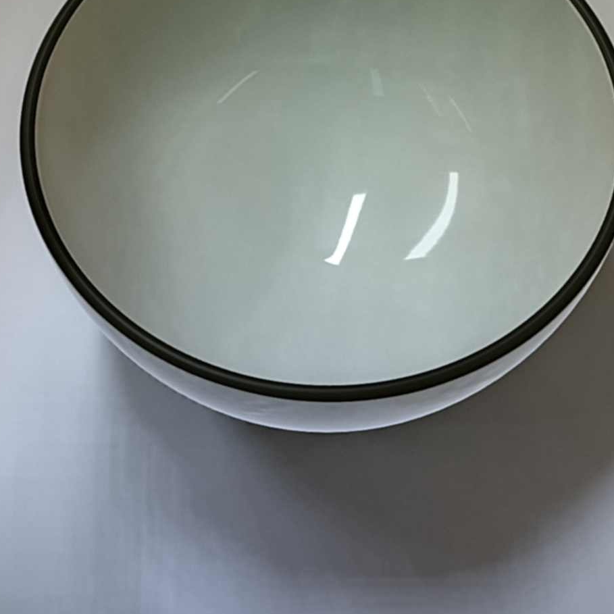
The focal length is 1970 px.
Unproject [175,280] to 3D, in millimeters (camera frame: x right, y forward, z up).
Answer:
(-27, 398, 5)

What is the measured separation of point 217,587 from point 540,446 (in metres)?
0.07

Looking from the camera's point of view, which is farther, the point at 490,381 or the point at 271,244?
the point at 271,244

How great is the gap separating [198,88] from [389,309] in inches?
2.42

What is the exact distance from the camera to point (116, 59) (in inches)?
15.48

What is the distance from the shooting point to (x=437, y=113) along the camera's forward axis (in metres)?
0.41

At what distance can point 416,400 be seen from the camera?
1.125ft

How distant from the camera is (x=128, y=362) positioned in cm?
40.9

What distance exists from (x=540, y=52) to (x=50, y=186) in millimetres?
101

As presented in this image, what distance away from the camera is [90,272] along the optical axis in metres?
0.37

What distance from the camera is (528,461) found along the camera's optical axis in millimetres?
399

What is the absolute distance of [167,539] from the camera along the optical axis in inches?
15.40

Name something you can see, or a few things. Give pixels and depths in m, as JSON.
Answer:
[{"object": "white bowl", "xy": [252, 134], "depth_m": 0.415}]

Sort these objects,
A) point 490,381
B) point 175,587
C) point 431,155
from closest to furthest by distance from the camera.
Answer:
1. point 490,381
2. point 175,587
3. point 431,155

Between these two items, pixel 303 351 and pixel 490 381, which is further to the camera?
pixel 303 351

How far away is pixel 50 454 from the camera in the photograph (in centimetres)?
39.9

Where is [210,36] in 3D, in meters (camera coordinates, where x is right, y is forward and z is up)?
(-0.020, 0.407, 0.056)

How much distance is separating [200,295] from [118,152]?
0.109 ft
